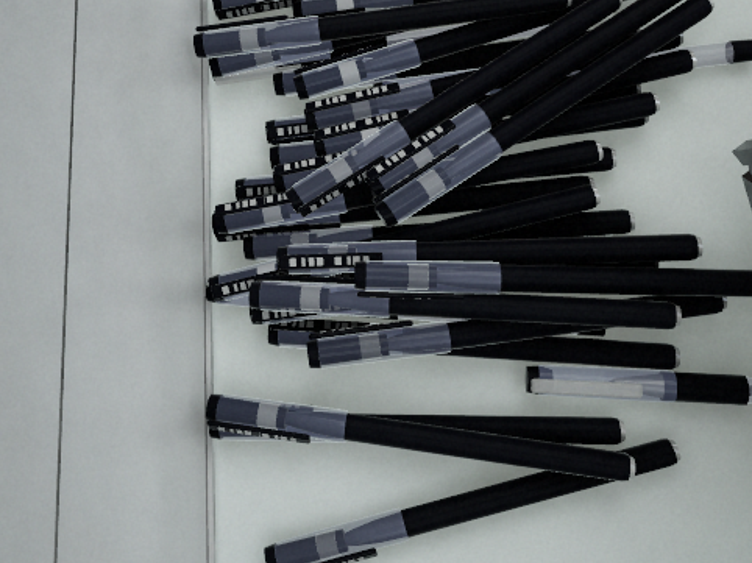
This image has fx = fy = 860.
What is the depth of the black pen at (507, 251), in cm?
30.2
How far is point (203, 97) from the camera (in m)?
0.372
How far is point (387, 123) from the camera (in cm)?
33.5
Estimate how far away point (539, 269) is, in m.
0.302
